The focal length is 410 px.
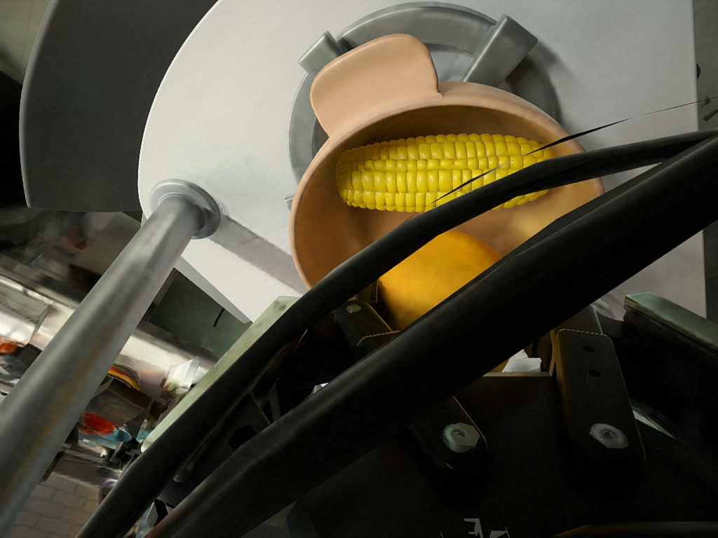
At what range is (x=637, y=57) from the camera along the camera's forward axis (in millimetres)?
179

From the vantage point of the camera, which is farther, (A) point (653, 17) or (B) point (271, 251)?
(B) point (271, 251)

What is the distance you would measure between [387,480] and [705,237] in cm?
159.5

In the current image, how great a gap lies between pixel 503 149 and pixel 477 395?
0.10 metres

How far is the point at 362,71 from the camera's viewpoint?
0.12 meters

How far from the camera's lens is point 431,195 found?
15.9 cm

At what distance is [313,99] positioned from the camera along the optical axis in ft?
0.41

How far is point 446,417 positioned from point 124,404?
0.94m

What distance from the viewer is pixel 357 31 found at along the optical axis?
17.1cm

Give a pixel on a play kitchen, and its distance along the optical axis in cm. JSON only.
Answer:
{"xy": [69, 385], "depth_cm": 15.3}

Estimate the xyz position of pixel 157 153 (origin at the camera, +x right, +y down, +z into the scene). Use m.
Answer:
(-0.114, -0.066, 0.230)

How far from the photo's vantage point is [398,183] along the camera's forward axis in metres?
0.16

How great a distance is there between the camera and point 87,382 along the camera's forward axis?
0.523 feet

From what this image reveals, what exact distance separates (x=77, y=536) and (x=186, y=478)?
37 millimetres

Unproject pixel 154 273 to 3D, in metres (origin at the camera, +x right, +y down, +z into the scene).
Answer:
(-0.102, 0.002, 0.203)

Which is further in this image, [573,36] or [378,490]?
[573,36]

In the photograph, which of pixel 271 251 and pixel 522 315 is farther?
pixel 271 251

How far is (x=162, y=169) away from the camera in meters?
0.24
